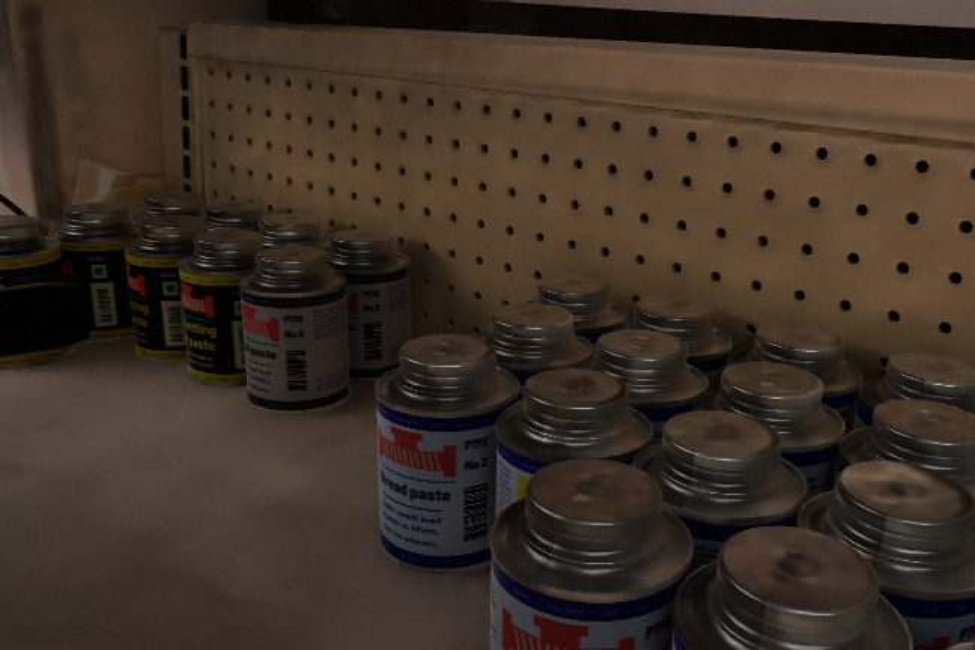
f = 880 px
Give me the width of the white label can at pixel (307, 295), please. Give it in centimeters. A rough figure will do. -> 6 centimetres
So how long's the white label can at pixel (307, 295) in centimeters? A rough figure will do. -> About 11 centimetres, I think.
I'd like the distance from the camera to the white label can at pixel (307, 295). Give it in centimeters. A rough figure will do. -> It's about 54 centimetres away.
